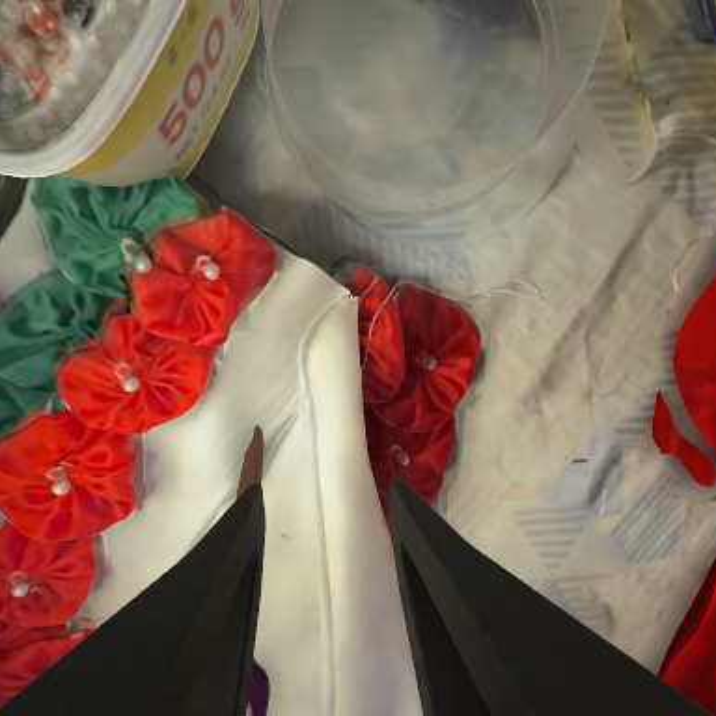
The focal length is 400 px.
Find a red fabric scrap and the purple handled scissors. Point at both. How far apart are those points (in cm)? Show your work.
Red fabric scrap: pixel (660, 437), depth: about 20.7 cm
Purple handled scissors: pixel (254, 463), depth: about 18.2 cm
Gap across the image: about 20.7 cm
Depth gap = 20.7 - 18.2 = 2.5 cm
Total distance = sqrt(gap across the image^2 + depth gap^2) = sqrt(20.7^2 + 2.5^2) = 20.9 cm
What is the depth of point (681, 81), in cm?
19.1
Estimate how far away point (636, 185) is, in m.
0.198
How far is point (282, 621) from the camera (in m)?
0.207
